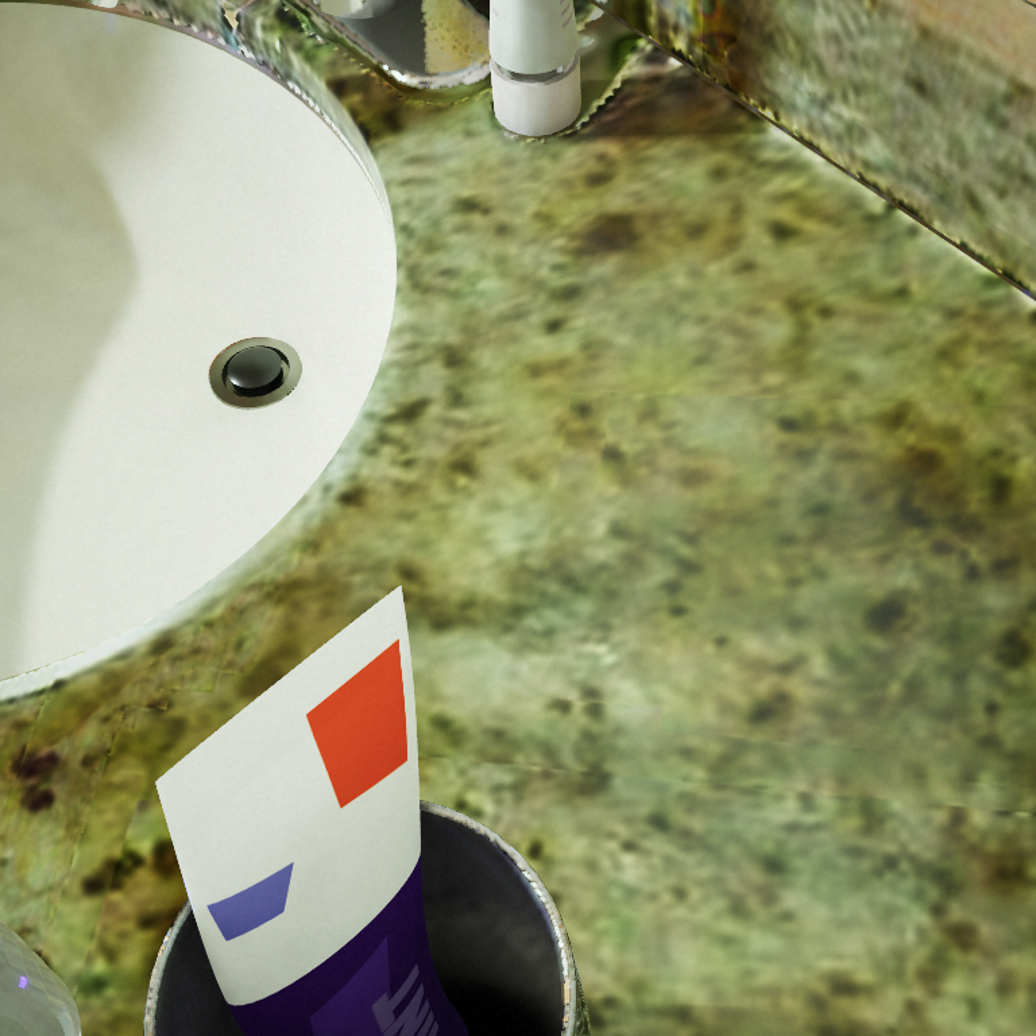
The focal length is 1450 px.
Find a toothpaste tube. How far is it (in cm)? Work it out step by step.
Pixel: (313, 948)
Opposite edges: (174, 849), (419, 812)
Size in pixels = sqrt((419 - 174)^2 + (849 - 812)^2) = 248 px
Physical size ≈ 4.6 cm
Distance from the camera = focal length * physical size / size in pixels = 1450 * 4.6 / 248 = 26.9 cm
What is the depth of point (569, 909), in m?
0.383
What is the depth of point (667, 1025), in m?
0.364
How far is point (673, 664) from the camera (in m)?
0.424
